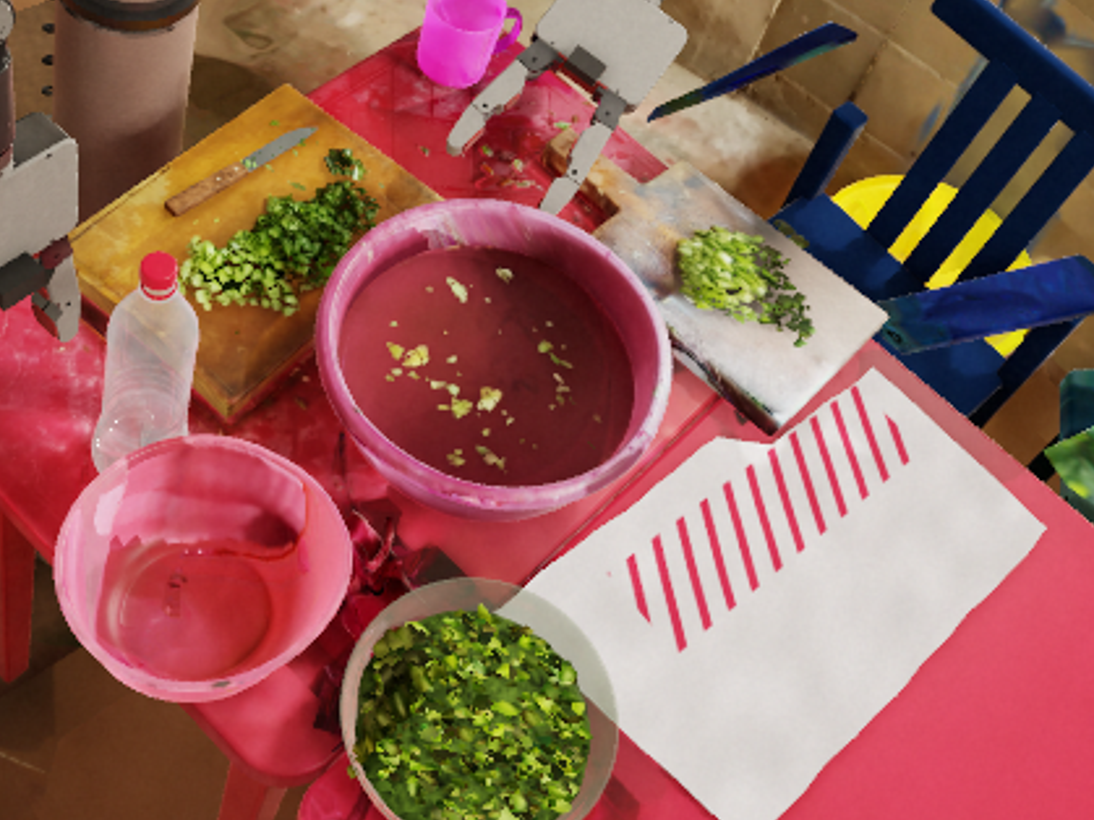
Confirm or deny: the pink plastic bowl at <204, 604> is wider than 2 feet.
Nope
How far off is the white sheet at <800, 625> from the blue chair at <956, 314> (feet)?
They're about 2.1 feet apart.
